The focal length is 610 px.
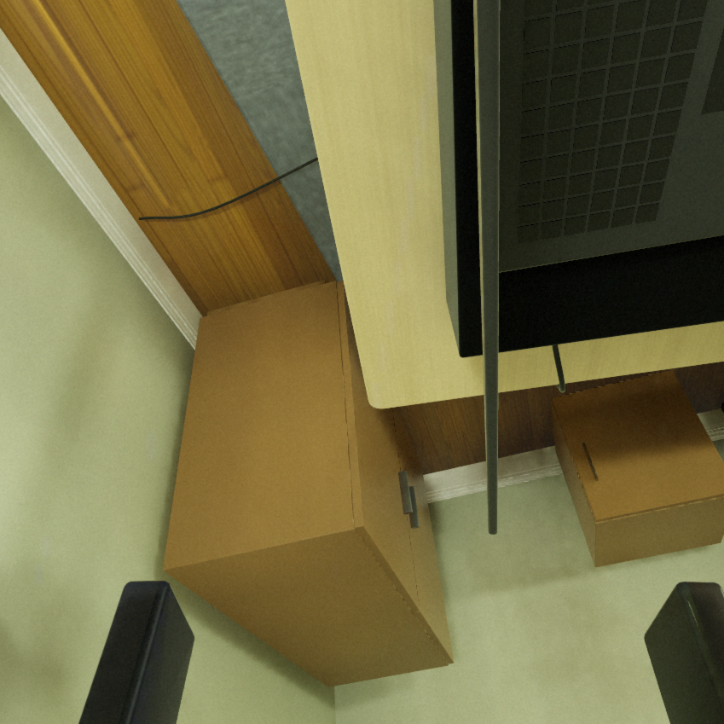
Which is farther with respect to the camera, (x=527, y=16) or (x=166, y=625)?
(x=527, y=16)

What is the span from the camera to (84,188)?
1.417 metres

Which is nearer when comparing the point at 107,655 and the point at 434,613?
the point at 107,655

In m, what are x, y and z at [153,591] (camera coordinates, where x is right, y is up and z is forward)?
(-0.034, -0.038, 0.101)

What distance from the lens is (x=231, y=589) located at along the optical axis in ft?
4.655

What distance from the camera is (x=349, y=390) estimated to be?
4.867 feet

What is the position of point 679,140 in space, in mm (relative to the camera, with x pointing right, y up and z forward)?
(226, 158, 423)

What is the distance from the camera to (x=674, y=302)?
0.565 meters

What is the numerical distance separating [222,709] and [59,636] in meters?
0.597

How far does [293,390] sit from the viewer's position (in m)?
1.532

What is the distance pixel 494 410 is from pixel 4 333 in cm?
105.6

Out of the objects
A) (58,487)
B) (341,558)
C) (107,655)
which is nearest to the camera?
(107,655)

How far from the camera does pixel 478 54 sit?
0.504 ft

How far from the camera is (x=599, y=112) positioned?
0.404m

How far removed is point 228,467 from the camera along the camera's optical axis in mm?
1437

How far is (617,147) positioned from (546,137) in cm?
5.4

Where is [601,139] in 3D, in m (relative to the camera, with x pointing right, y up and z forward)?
(0.168, 0.156, 0.419)

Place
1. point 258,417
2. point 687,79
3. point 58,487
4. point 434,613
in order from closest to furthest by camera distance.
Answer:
point 687,79 → point 58,487 → point 258,417 → point 434,613

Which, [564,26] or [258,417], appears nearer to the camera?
[564,26]

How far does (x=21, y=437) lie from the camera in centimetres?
105.0

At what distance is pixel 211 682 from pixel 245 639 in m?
0.224

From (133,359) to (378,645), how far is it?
1104 millimetres

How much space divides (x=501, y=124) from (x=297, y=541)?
1.037 metres
